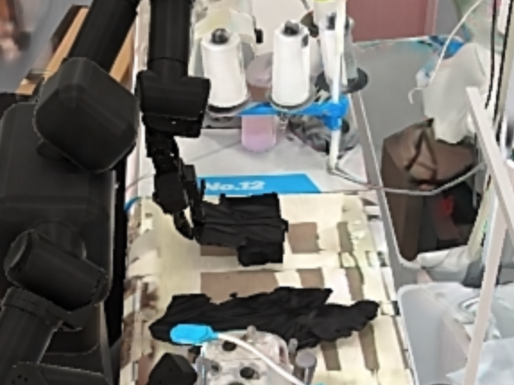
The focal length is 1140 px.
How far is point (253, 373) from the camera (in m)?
1.741
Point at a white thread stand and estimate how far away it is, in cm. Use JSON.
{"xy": [335, 108], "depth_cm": 240.6}
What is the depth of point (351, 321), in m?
2.138
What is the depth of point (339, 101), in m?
2.405
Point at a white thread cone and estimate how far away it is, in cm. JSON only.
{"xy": [217, 42], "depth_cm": 228.2}
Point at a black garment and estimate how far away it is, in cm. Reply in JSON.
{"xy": [253, 213], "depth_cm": 232.6}
